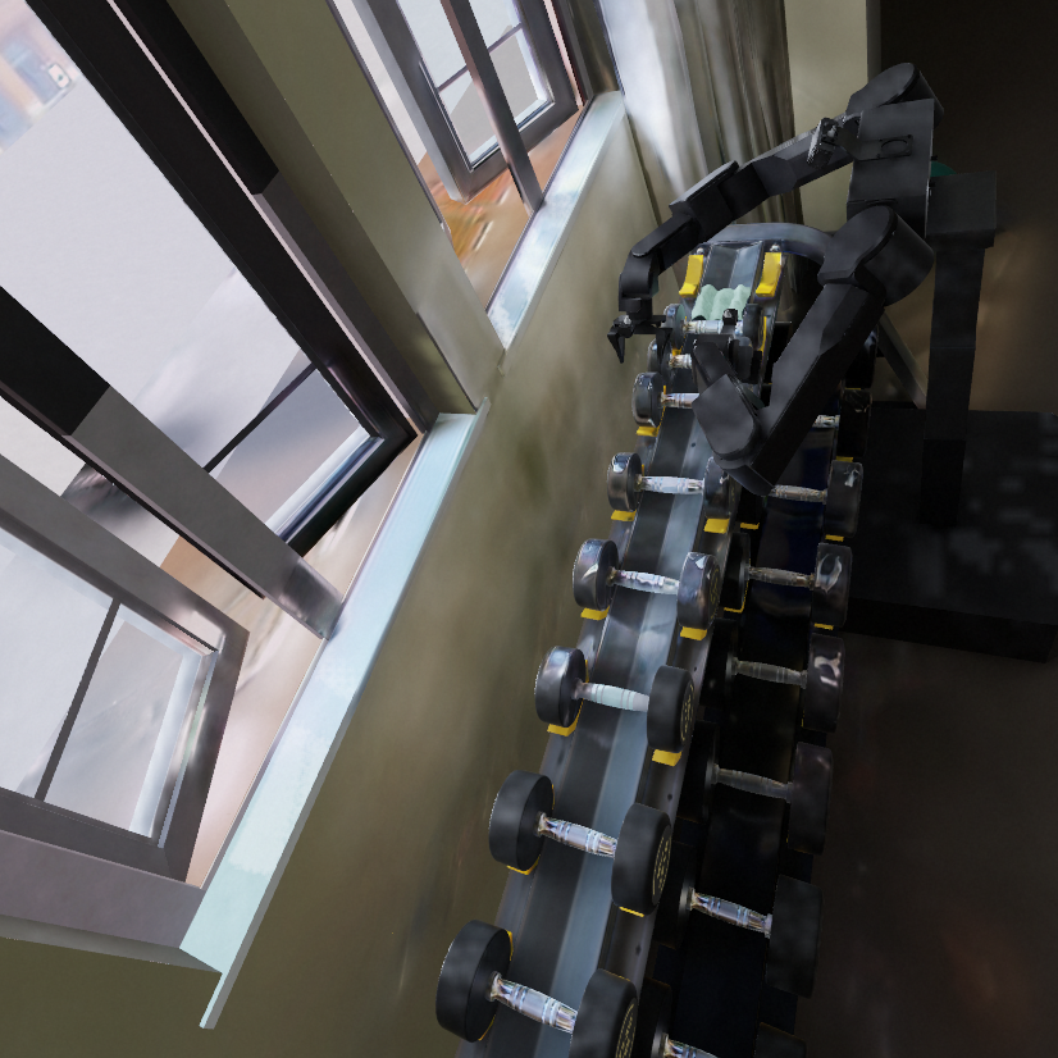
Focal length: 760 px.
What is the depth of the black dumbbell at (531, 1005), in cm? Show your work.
Real size ≈ 28.2 cm
Opposite edges: (441, 966), (631, 1050)
Size in pixels = √((631 - 441)² + (1050 - 966)²) = 208 px
Distance from the camera = focal length · real size / size in pixels = 760 · 28.2 / 208 = 103.0 cm
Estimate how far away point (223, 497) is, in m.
1.113
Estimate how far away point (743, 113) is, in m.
2.176
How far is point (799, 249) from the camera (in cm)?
196.2
